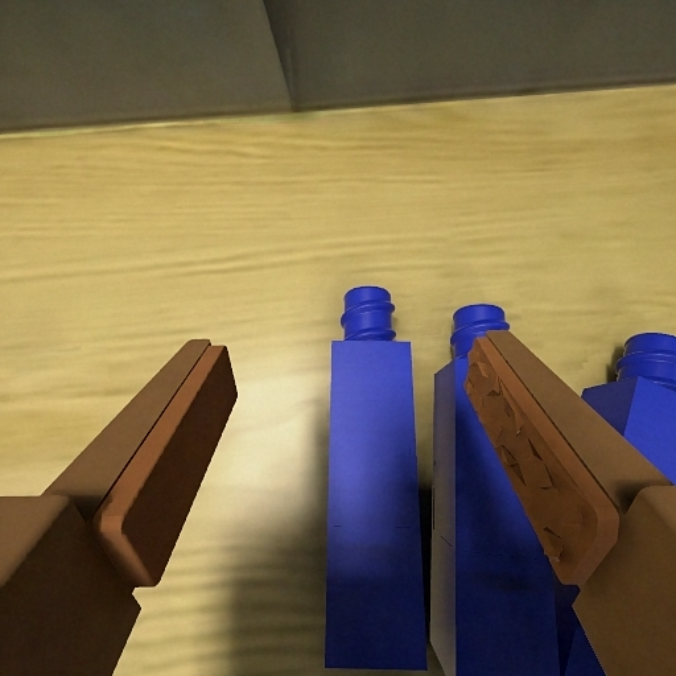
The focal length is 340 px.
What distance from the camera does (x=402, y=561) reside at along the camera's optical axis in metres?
0.11

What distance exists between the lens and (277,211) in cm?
18.0

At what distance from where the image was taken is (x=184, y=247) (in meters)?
0.17

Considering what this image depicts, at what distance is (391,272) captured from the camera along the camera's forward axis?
0.17m

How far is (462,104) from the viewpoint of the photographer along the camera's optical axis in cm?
20.1

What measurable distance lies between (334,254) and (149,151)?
12.3 centimetres

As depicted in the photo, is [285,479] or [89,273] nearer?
[285,479]

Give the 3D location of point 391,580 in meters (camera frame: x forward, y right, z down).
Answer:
(0.105, 0.016, 0.074)

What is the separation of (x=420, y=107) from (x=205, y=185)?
132 millimetres

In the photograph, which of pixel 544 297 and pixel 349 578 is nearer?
pixel 349 578

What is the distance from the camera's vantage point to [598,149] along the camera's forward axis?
19.0cm

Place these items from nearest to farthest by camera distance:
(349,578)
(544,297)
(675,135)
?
(349,578)
(544,297)
(675,135)

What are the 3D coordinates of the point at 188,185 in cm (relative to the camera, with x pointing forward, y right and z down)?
(18.5, -8.1, -8.2)

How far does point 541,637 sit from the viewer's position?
0.10 metres

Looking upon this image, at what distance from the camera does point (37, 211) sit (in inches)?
7.13

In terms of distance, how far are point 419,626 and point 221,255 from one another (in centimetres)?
16.7

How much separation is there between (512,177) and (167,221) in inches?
7.29
